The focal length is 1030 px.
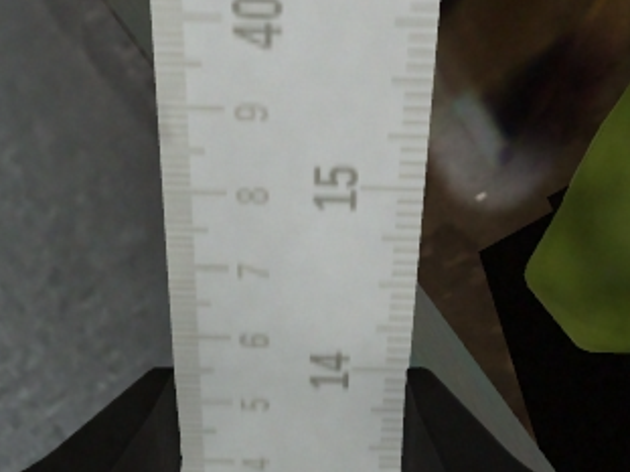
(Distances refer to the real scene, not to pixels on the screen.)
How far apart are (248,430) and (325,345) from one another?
0.02m

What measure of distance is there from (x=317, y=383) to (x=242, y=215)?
0.084 feet

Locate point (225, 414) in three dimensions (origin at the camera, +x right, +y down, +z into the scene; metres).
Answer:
(-0.012, 0.023, 0.133)

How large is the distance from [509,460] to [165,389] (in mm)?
44

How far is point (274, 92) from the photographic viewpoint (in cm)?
11.2

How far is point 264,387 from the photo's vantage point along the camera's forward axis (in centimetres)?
13.1

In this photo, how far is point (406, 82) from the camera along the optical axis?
11.1cm

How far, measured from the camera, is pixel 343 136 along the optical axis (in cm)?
11.4

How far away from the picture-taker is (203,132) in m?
0.11

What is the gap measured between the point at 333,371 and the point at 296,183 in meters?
0.03

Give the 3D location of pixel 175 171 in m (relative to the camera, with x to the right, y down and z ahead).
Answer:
(-0.016, -0.007, 0.117)

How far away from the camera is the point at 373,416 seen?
133mm

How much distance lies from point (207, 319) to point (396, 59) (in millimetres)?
39

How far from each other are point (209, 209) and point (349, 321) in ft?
0.07

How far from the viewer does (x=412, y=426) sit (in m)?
0.12

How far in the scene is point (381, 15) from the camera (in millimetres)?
108

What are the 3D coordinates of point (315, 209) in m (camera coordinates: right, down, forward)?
(0.000, -0.003, 0.119)

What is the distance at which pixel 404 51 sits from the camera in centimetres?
11.0
